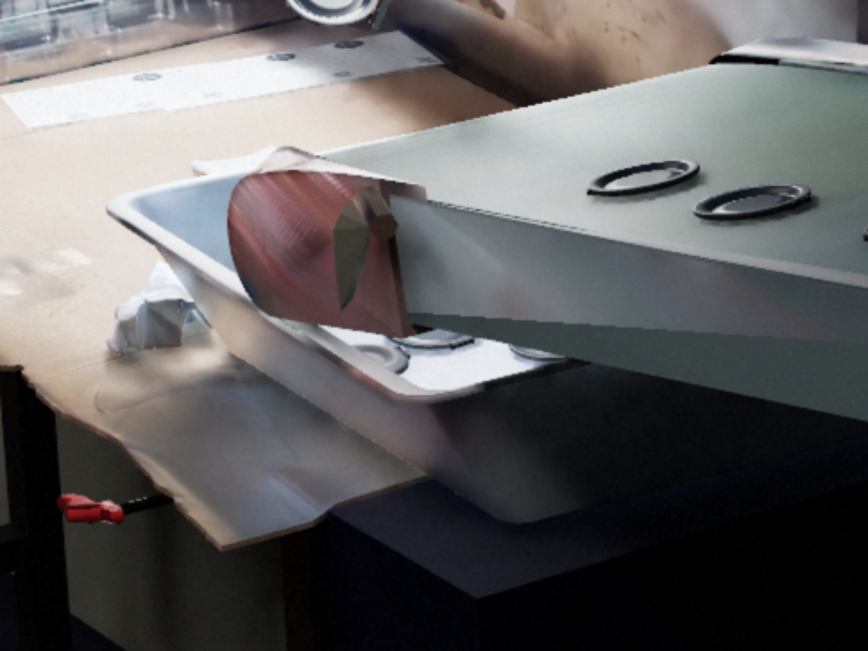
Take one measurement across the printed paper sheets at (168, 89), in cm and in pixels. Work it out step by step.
Actual size ≈ 33.2 cm
Opposite edges: (14, 114), (424, 48)
Size in pixels = √((424 - 14)² + (114 - 48)²) = 415 px
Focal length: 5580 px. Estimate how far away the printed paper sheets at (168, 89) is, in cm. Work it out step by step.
Distance = focal length · actual size / size in pixels = 5580 · 33.2 / 415 = 446.4 cm
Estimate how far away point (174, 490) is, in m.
3.56
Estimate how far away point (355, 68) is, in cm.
430.8
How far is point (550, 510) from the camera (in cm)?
345.2
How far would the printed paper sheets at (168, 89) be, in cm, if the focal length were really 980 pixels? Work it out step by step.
Distance = focal length · actual size / size in pixels = 980 · 33.2 / 415 = 78.4 cm
